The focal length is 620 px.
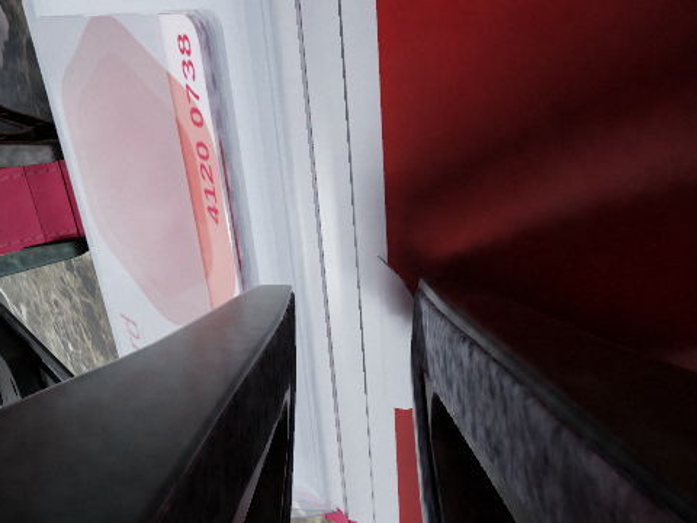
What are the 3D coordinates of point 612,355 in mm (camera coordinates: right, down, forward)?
(16, 6, 38)

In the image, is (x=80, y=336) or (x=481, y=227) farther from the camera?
(x=80, y=336)

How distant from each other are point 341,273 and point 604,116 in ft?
0.158

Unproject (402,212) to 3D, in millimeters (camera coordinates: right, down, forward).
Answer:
(6, -6, 74)

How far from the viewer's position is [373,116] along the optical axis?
2.89 inches

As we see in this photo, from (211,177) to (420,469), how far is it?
0.049m

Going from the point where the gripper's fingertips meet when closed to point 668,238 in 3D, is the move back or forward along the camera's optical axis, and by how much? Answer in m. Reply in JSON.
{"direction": "back", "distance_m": 0.027}

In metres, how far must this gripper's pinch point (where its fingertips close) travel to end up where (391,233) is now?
0.014

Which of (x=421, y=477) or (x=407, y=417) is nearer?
(x=421, y=477)

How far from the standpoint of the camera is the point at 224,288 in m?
0.098

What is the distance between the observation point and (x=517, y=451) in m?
0.035

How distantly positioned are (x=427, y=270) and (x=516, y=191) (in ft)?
0.059

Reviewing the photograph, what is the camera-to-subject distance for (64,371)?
0.911 feet

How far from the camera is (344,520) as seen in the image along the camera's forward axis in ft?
0.389

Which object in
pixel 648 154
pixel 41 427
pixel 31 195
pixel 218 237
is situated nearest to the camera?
pixel 41 427

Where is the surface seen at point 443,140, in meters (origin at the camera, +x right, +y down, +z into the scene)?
(0.010, -0.013, 0.065)

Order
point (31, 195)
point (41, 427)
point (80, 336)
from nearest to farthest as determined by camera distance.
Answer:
point (41, 427) → point (31, 195) → point (80, 336)

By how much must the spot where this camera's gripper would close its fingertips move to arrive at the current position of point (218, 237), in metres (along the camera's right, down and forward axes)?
(-0.019, -0.013, 0.017)

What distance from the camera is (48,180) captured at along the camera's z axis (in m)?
0.149

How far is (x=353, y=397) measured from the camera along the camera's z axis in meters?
0.101

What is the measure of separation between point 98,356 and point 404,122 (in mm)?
189

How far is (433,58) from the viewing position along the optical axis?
6.3 centimetres

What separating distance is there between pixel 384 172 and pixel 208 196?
0.098ft

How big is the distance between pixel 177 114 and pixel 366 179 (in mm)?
31

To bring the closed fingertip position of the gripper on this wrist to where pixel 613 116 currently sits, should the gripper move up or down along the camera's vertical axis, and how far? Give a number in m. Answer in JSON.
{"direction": "up", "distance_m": 0.020}

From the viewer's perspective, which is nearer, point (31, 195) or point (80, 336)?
point (31, 195)

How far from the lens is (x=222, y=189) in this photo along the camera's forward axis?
0.088 meters
